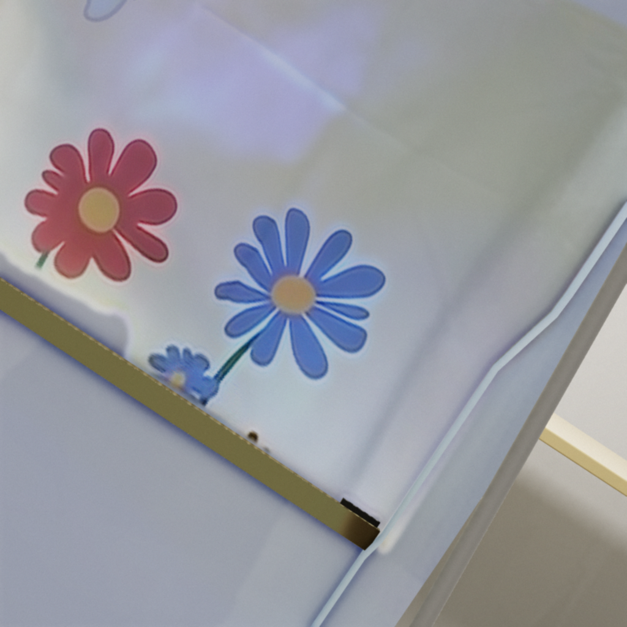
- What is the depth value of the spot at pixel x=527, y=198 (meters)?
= 2.42
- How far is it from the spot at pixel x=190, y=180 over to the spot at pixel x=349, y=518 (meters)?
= 0.37
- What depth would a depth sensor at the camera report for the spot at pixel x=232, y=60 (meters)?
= 2.41
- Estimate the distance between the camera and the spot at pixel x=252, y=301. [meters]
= 2.43
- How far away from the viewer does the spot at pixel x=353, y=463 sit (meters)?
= 2.43
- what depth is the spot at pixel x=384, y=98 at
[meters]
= 2.42
